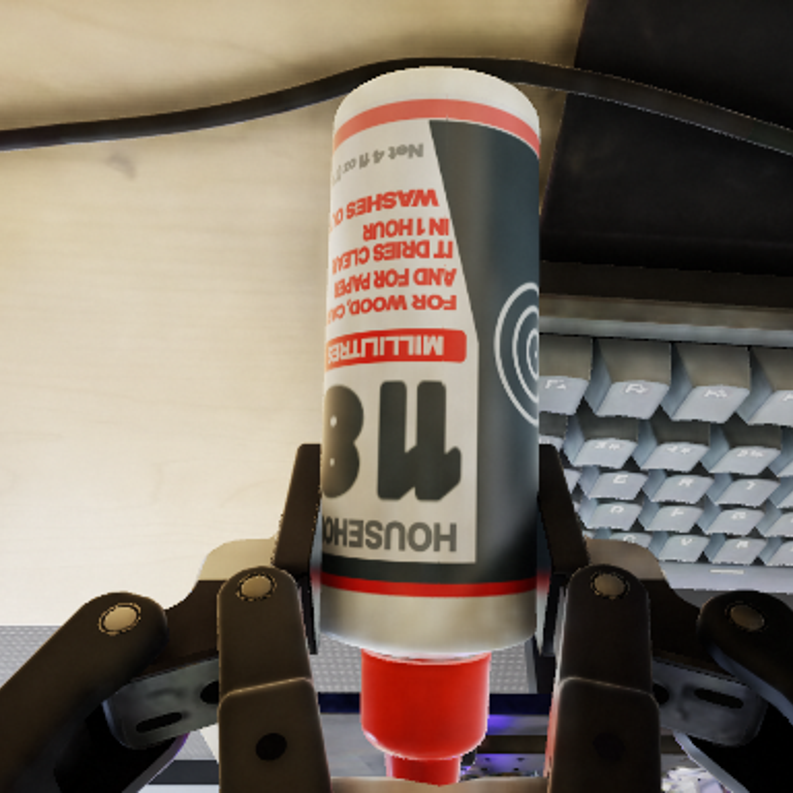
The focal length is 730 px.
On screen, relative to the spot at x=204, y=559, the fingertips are higher.
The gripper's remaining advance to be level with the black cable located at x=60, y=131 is 4.3 centimeters.
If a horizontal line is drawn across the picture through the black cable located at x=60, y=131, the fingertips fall below it.
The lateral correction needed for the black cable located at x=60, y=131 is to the left.
